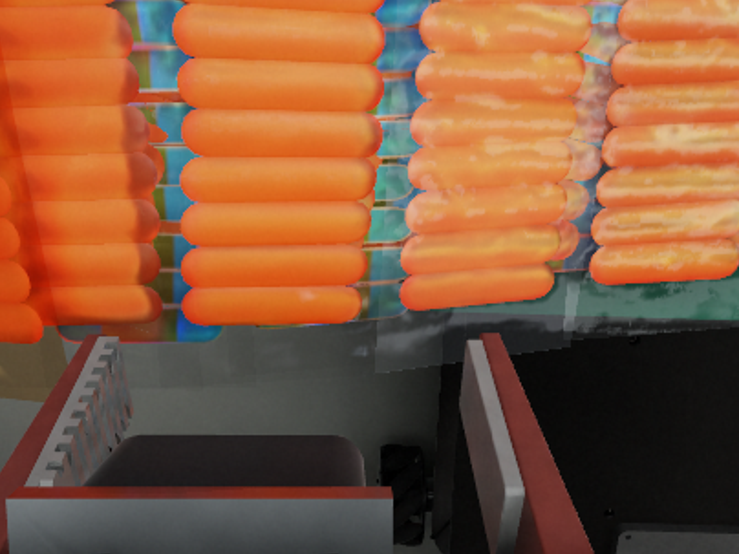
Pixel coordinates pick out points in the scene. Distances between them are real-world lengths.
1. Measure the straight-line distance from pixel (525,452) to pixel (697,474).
81.6 centimetres
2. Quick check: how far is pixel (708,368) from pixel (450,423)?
34.7 centimetres
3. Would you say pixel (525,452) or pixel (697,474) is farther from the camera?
pixel (697,474)
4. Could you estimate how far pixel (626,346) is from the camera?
77.8 centimetres
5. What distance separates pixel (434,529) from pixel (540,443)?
99.4 centimetres
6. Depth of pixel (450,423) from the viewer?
99.7 centimetres
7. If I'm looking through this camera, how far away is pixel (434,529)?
104.9 centimetres
